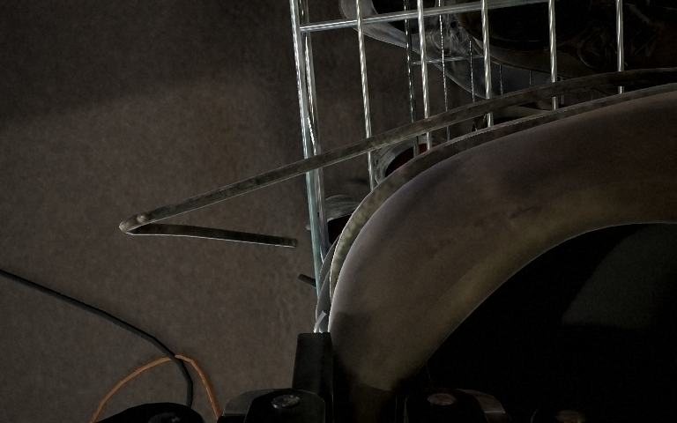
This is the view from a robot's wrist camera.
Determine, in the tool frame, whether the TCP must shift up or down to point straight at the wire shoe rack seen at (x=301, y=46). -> Up
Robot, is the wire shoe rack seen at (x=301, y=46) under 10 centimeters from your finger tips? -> No
